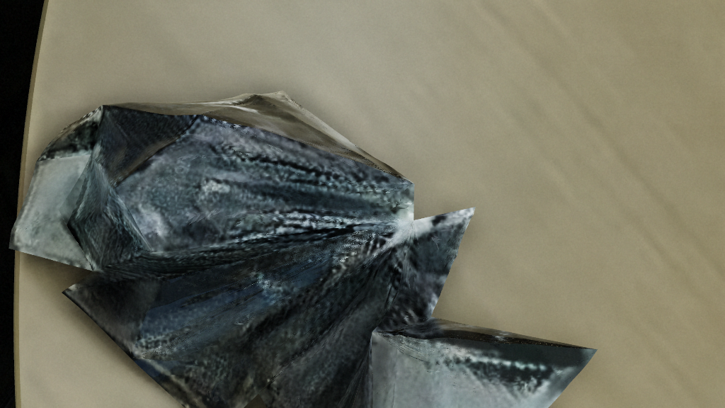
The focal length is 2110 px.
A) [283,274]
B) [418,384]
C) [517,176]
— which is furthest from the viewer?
[517,176]

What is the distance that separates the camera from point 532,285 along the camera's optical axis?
0.466 metres

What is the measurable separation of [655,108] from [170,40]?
0.114 meters

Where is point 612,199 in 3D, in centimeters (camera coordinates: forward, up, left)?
(47.4, 0.1, -5.6)

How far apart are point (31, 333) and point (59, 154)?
4.0 cm

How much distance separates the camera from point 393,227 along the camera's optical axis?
17.29 inches

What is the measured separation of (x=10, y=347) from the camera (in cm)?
114.8

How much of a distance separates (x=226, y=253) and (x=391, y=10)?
0.087 metres

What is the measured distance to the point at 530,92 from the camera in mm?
486

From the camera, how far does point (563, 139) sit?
481 mm

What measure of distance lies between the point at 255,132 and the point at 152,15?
0.071 metres

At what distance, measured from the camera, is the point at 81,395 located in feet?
1.504

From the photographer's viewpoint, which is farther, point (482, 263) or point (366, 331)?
point (482, 263)

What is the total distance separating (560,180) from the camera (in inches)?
18.75

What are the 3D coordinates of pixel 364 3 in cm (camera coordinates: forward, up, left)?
(49.7, 4.7, 0.0)

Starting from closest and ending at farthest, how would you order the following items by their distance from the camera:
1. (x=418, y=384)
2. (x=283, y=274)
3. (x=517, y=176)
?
(x=418, y=384) → (x=283, y=274) → (x=517, y=176)

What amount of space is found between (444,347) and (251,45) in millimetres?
111

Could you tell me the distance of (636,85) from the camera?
0.486m

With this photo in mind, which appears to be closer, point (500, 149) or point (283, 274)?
point (283, 274)

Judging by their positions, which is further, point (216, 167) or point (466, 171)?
point (466, 171)

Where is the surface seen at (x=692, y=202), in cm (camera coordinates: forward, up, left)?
(47.3, 0.0, -7.4)

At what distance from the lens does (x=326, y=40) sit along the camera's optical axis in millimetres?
493
